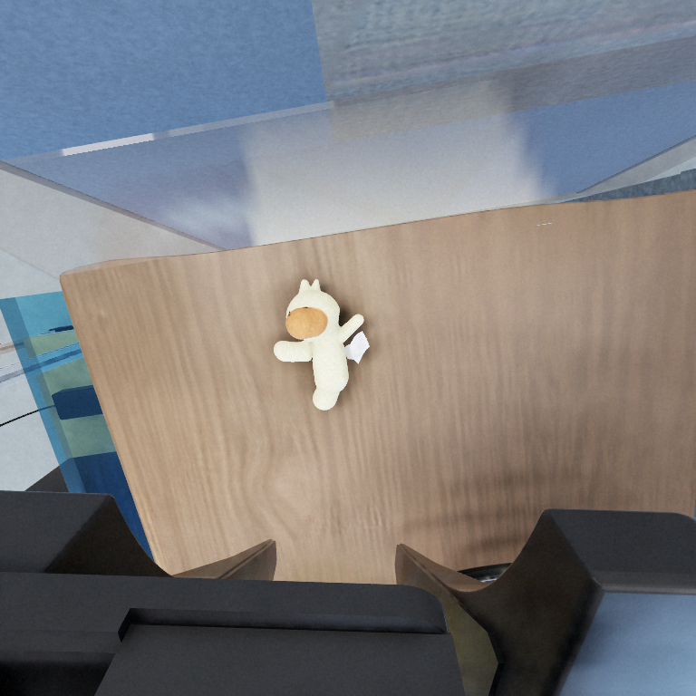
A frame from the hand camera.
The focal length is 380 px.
The distance from the camera to the cream plush toy near [318, 310] is 21.0 cm.
In camera coordinates, the point at [247, 501] has a depth of 27.3 cm.
The cream plush toy near [318, 310] and the point at [668, 507] sit about 28.4 cm from each other.
Along the camera's viewing axis, the point at [668, 507] is 27.2 cm out.
From the look of it, the point at [468, 374] is 24.9 cm from the camera.
Looking through the camera, the point at [424, 603] is about 3.6 cm away.
The real-world distance between the point at [424, 603] and the point at [468, 374] is approximately 22.5 cm.
The 3D distance between the point at [247, 501] and the point at [405, 414] comes to 12.8 cm.
